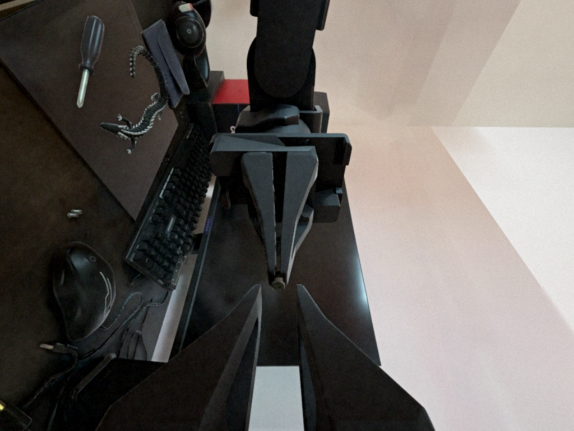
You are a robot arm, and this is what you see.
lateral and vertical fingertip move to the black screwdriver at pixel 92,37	Left: 0.24 m; up: 0.16 m.
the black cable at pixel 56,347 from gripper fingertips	0.32 m.
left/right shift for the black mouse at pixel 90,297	Left: 0.23 m.
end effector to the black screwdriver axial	0.29 m.
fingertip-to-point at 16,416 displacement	Left: 0.24 m; down: 0.18 m; forward: 0.04 m.
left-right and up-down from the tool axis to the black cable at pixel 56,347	Left: 0.26 m; down: 0.17 m.
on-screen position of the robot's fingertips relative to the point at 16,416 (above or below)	Above.
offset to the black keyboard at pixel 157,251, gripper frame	Left: 0.24 m; down: 0.17 m; forward: 0.30 m.
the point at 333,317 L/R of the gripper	Right.
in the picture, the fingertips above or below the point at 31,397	Above.
